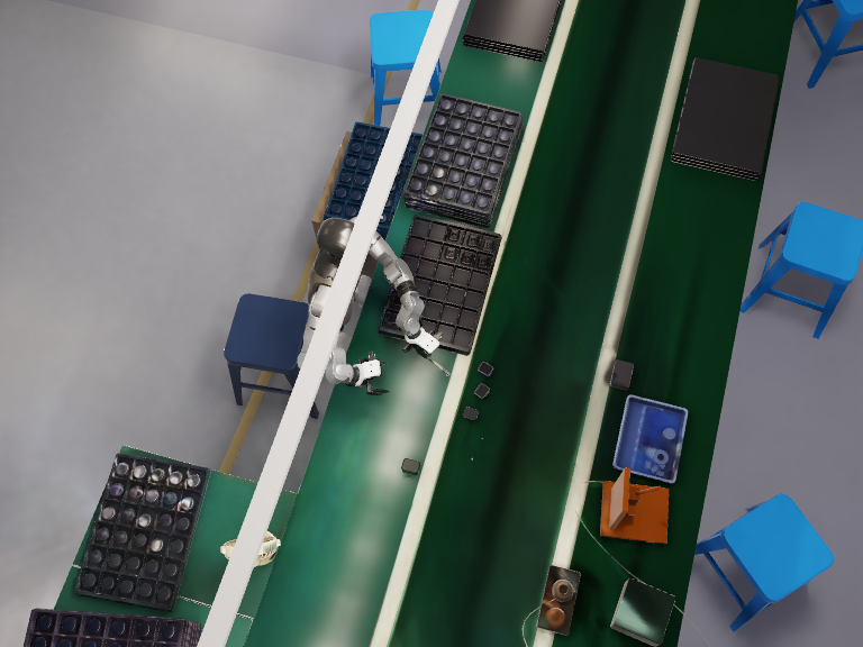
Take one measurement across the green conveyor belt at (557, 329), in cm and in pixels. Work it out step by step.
Real span ≈ 40.0 cm
Endpoints: (486, 308), (602, 342)
Span in pixels = √((602 − 486)² + (342 − 308)²) = 121 px
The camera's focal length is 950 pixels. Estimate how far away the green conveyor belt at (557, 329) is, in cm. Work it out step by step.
Distance from the camera = focal length × real span / span in pixels = 950 × 40.0 / 121 = 314.0 cm
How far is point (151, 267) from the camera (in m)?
4.152
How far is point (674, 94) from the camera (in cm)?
354.0
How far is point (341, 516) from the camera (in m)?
2.947
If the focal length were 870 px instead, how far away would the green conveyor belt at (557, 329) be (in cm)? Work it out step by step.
Distance from the camera = focal length × real span / span in pixels = 870 × 40.0 / 121 = 287.6 cm
